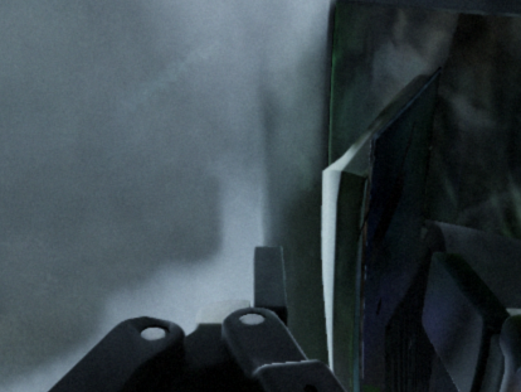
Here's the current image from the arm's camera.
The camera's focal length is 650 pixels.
Relative to where the gripper currently aims, the point at [400, 223] lies 0.8 inches to the right and 0.1 inches up.
Aligning the fingers with the point at [332, 96], as seen in the wrist camera, takes a vertical move of 1.3 inches up.
Along the camera's viewing axis, the point at [332, 96] is 8.8 inches out.
